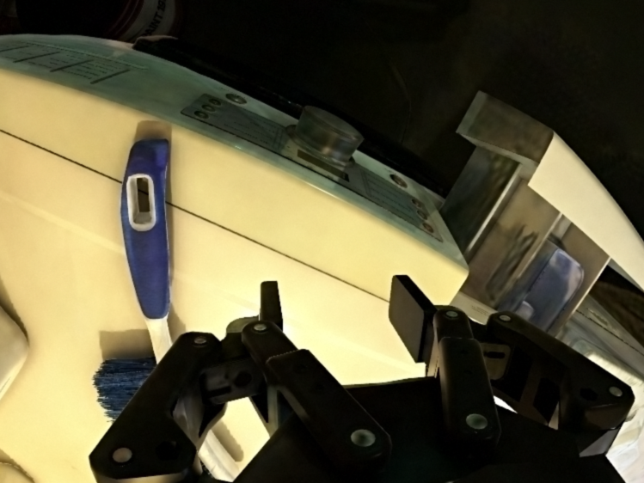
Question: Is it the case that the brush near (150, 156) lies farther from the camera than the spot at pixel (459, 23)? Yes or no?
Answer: No

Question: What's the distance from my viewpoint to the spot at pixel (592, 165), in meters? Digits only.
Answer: 1.353

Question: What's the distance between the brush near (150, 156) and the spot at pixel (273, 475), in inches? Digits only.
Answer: 7.3

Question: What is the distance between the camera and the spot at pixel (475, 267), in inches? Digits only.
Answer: 16.0

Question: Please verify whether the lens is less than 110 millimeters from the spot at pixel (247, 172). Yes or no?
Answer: No

